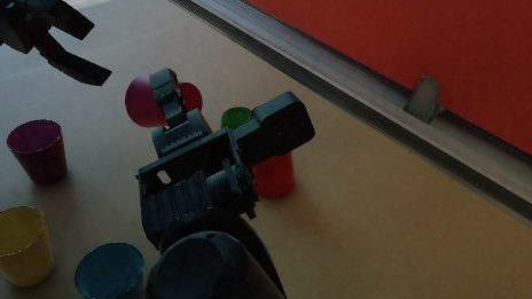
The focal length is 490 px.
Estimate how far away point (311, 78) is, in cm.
100.9
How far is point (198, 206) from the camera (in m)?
0.40
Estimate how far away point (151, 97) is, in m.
0.62
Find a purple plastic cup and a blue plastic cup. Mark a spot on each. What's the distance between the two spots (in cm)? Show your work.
Purple plastic cup: pixel (29, 150), depth ≈ 77.4 cm
Blue plastic cup: pixel (98, 283), depth ≈ 59.7 cm
Offset in the image plane ≈ 23.4 cm
Depth offset = 77.4 - 59.7 = 17.7 cm
Total distance = sqrt(offset in the image plane^2 + depth offset^2) = sqrt(23.4^2 + 17.7^2) = 29.3 cm
